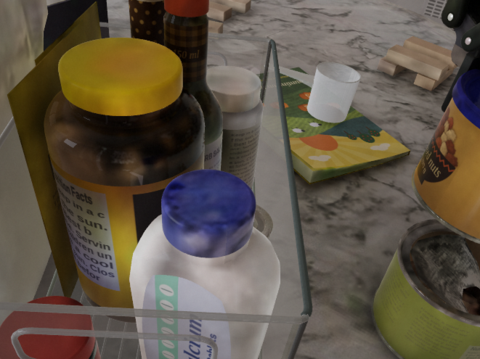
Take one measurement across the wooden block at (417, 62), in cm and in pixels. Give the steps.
Real size ≈ 7.8 cm
Edges: (387, 51), (445, 73)
Size in the image = sqrt((445 - 387)^2 + (73 - 51)^2) = 62 px
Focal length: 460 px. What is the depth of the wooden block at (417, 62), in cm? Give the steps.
Depth = focal length * real size / size in the image = 460 * 7.8 / 62 = 57.9 cm
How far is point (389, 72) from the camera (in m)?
0.612
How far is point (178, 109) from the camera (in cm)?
22.7
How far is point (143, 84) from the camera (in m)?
0.203
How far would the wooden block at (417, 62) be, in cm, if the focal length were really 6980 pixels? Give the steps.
Depth = focal length * real size / size in the image = 6980 * 7.8 / 62 = 878.1 cm
